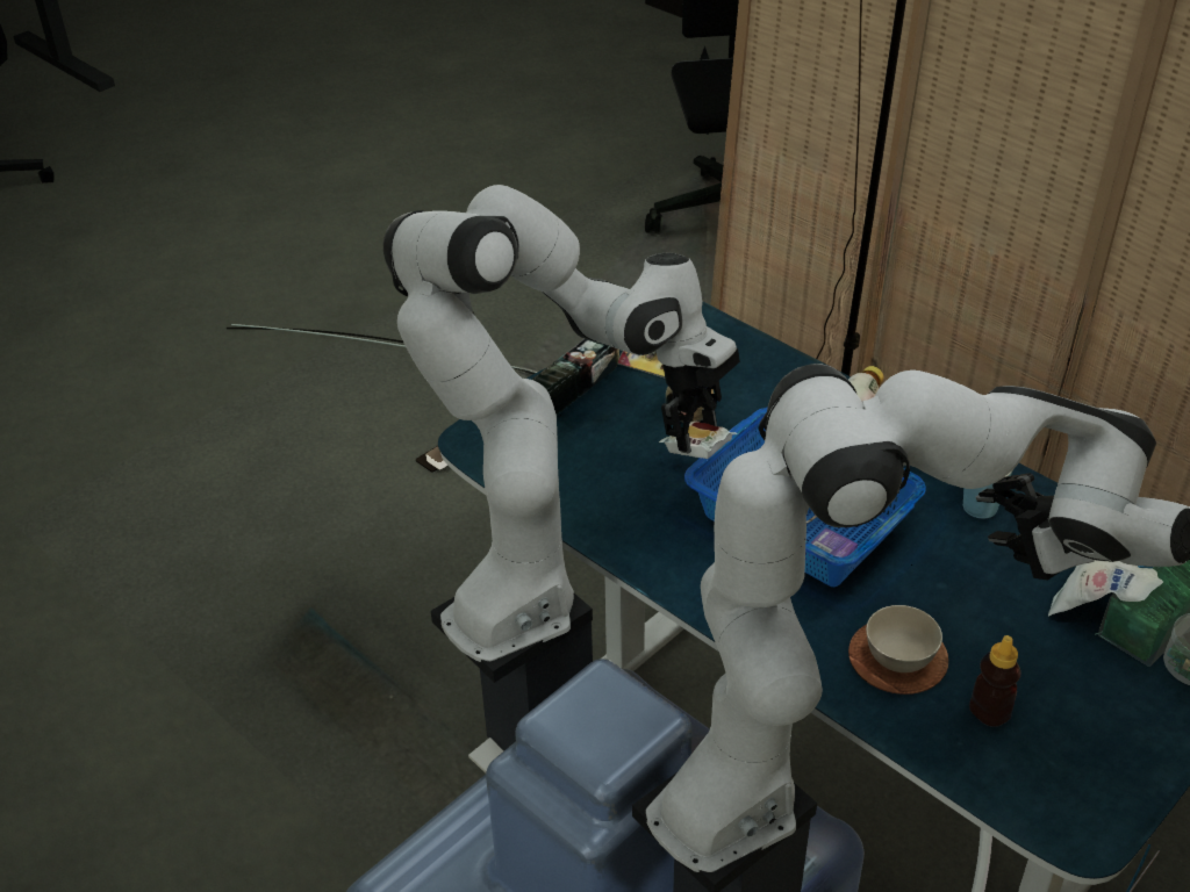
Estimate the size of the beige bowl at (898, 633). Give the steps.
Physical size ≈ 11.9 cm
Edges: (866, 638), (942, 638)
Size in pixels = 942 − 866 = 76 px
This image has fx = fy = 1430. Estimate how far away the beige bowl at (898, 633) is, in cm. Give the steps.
Depth = focal length × physical size ÷ size in pixels = 1430 × 11.9 ÷ 76 = 223.9 cm
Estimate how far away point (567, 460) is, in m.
2.659
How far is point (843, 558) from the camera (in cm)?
230.9
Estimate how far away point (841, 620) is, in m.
2.343
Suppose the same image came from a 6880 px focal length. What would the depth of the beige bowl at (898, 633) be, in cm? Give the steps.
Depth = focal length × physical size ÷ size in pixels = 6880 × 11.9 ÷ 76 = 1077.3 cm
